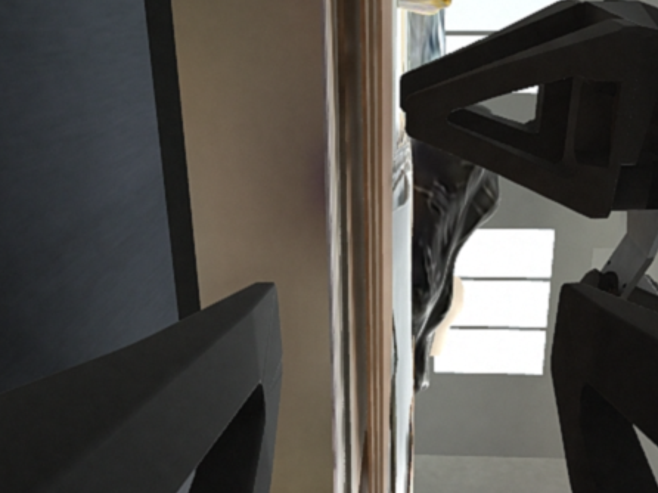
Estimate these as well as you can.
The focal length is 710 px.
The spot at x=433, y=269 vs the spot at x=654, y=368, which is nearer the lens?
A: the spot at x=654, y=368
B: the spot at x=433, y=269
A: the spot at x=654, y=368
The spot at x=559, y=27 vs the spot at x=422, y=306, which is nearer the lens?
A: the spot at x=422, y=306
B: the spot at x=559, y=27
B: the spot at x=559, y=27
The spot at x=269, y=369 vs the spot at x=528, y=183, which is nearer the lens?
A: the spot at x=528, y=183
B: the spot at x=269, y=369
B: the spot at x=269, y=369
What is the distance between the spot at x=422, y=306 and the spot at x=433, y=269, measured point to point?
A: 2.9 cm
B: 5.6 cm
B: 5.6 cm
Say the depth of the spot at x=620, y=449.
A: 8.0 cm
B: 5.4 cm
A: 8.0 cm
distance from the spot at x=559, y=27 to the spot at x=654, y=368?
A: 24.4 cm
B: 16.8 cm
C: 11.6 cm
A: 24.4 cm
Give the 3D distance separating the spot at x=620, y=449 and the spot at x=528, y=183.
A: 9.0 cm
B: 18.4 cm
B: 18.4 cm
